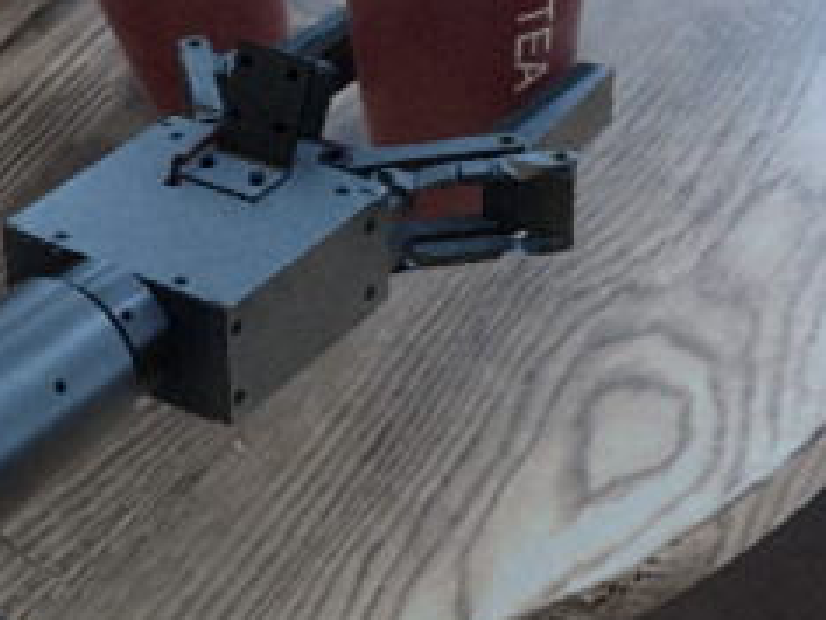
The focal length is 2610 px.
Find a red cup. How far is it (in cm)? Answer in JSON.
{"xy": [491, 22], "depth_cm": 81.7}
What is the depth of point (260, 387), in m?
0.73
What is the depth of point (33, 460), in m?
0.68
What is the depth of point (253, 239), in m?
0.74
